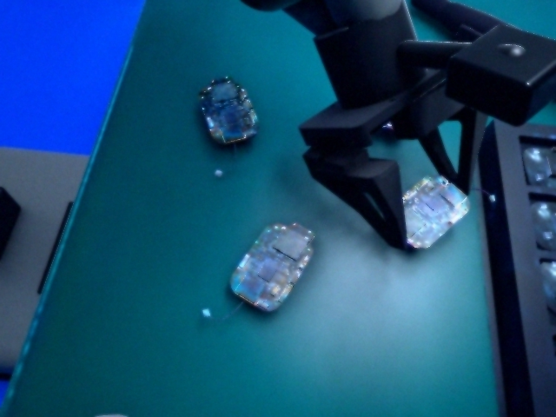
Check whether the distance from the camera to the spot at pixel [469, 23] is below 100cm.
Yes.
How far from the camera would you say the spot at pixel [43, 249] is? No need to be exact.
About 93cm from the camera.
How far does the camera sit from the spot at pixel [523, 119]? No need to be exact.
Close to 21cm.
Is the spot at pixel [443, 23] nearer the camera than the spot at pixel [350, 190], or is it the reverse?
The spot at pixel [350, 190], by the look of it.
